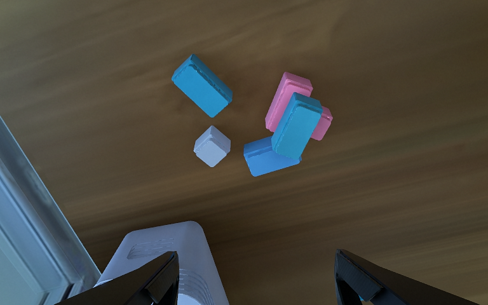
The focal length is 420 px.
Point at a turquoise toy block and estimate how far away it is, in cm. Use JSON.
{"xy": [297, 121], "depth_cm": 27.2}
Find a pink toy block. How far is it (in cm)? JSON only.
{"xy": [297, 84], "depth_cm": 28.5}
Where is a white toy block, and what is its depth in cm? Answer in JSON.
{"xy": [208, 152], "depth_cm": 30.6}
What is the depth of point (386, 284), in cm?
13.3
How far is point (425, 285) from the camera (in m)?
0.13
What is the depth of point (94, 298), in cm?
12.0
